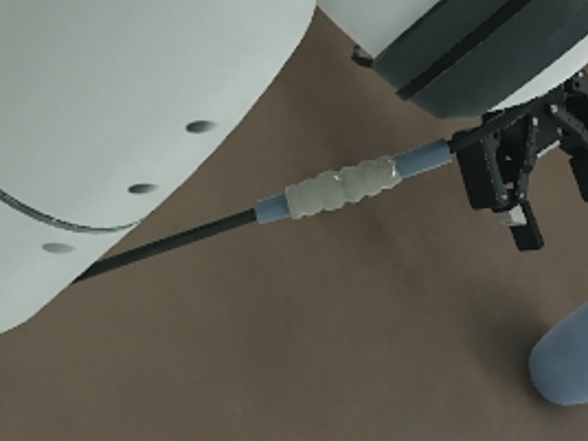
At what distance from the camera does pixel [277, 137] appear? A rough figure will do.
39 inches
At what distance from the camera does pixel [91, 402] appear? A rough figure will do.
32 inches
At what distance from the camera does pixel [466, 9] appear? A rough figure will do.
15 inches
